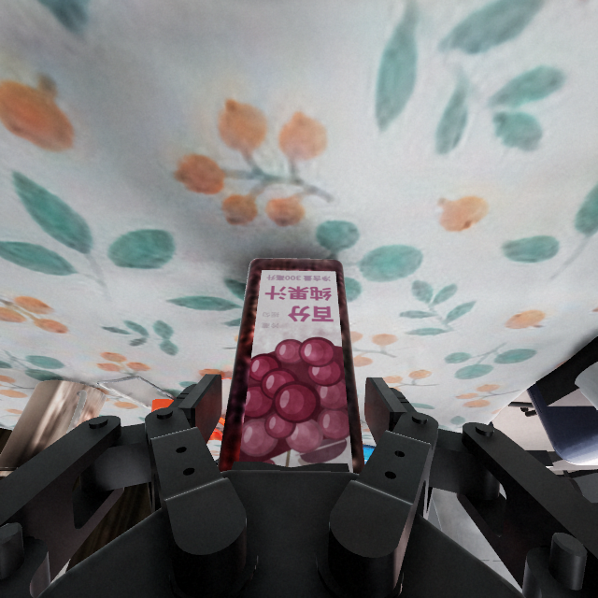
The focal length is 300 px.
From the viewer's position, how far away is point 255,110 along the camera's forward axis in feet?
0.383

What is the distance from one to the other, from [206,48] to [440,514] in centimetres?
75.3

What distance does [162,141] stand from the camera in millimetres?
126

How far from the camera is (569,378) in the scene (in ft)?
0.901

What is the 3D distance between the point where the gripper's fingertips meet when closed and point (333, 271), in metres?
0.068

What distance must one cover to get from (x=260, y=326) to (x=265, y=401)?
0.036m

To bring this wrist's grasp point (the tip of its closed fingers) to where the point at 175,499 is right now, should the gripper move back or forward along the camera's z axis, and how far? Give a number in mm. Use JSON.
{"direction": "back", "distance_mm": 91}

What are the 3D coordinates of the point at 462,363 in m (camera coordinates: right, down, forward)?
(0.156, 0.062, 0.285)

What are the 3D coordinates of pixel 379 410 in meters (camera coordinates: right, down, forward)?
(0.033, 0.045, 0.121)

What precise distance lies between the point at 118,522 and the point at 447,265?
146.6 cm

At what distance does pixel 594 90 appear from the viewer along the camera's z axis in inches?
4.33

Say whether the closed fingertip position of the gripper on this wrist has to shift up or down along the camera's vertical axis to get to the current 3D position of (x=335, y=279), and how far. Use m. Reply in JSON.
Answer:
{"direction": "up", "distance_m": 0.057}

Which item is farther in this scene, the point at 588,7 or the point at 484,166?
the point at 484,166

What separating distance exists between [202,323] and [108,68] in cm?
16.4

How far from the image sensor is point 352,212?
0.153 m

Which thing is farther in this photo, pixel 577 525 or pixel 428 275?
pixel 428 275

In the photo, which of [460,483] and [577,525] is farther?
[460,483]

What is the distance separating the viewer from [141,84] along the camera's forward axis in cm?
11.0

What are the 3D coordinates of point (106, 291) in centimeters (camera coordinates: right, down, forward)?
(-13.1, -0.5, 20.5)

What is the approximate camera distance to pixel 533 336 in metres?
0.245

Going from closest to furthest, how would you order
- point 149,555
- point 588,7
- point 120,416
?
1. point 149,555
2. point 588,7
3. point 120,416

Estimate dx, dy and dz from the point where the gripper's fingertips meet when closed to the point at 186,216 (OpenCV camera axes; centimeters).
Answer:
(-5.6, -8.9, 0.8)

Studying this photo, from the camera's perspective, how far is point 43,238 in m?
0.169

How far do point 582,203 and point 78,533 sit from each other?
0.770 ft

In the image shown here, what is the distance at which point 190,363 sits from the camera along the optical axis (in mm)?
290

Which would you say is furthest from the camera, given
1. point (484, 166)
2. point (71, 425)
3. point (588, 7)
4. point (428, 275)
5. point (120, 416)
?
point (120, 416)

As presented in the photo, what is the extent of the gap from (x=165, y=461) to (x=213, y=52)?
0.415ft
